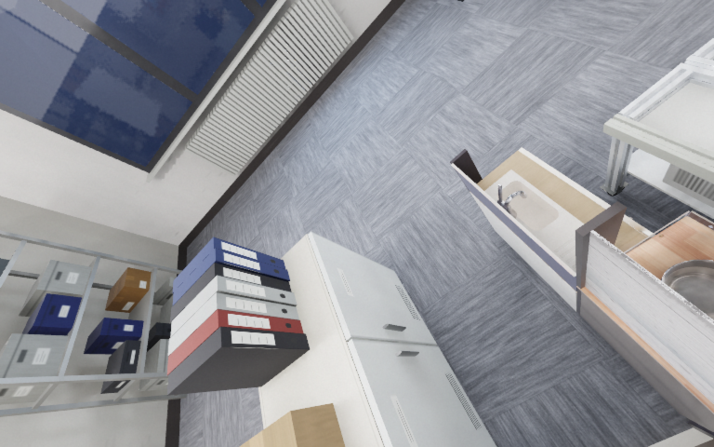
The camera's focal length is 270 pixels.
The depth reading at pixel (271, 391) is 875 mm.
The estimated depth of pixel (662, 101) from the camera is 725 mm.
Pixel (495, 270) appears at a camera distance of 1262 mm.
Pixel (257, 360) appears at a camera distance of 760 mm.
